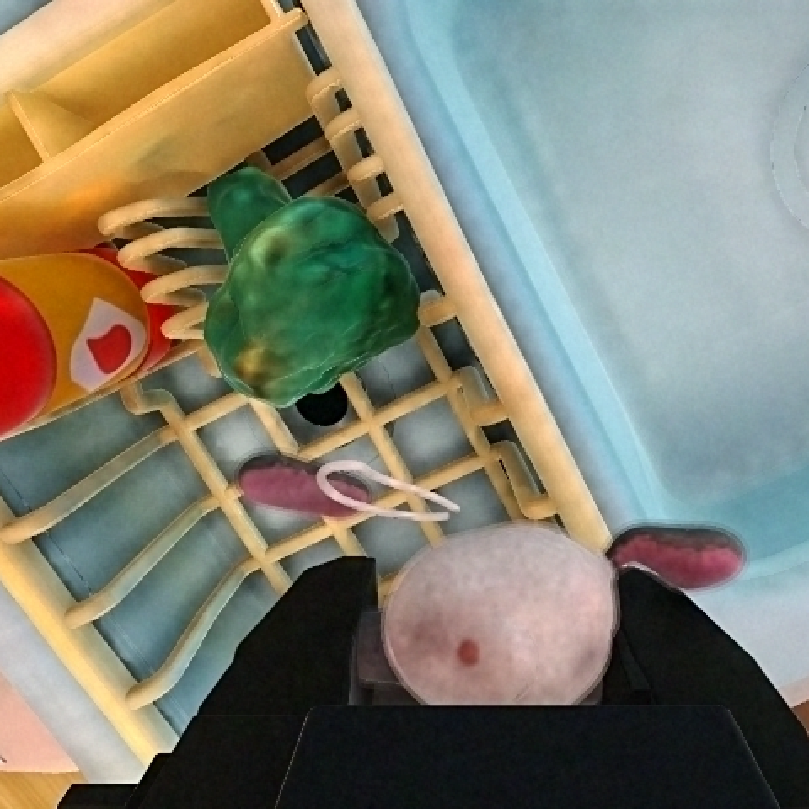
Query: Give the distance from the end effector fingertips to the yellow dish rack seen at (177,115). [cm]
Result: 11.9
Query: How far off is the green broccoli toy from the fingertips in each gripper direction (cm)? Positive means right and down and forward.
Result: [-3.9, -5.4, 3.0]
